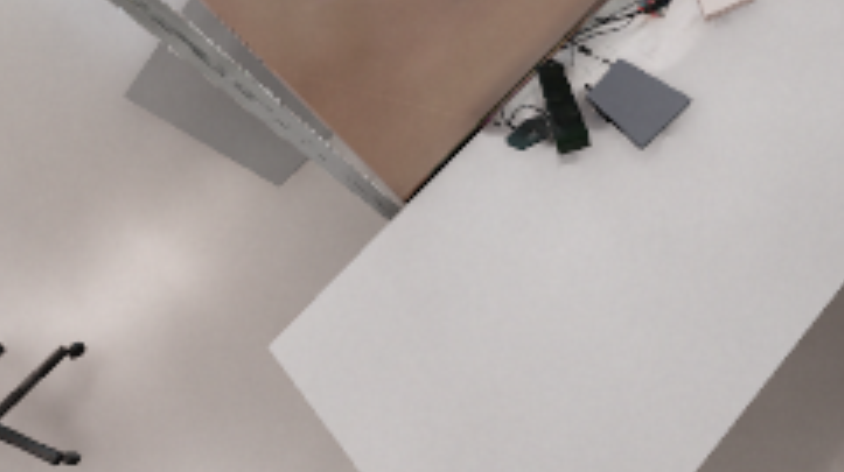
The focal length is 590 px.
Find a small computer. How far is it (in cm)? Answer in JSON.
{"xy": [625, 89], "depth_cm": 127.0}
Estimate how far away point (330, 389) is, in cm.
116.1
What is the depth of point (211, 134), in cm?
245.1
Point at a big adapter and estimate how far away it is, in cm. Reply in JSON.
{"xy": [569, 120], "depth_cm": 123.5}
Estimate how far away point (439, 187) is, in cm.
129.5
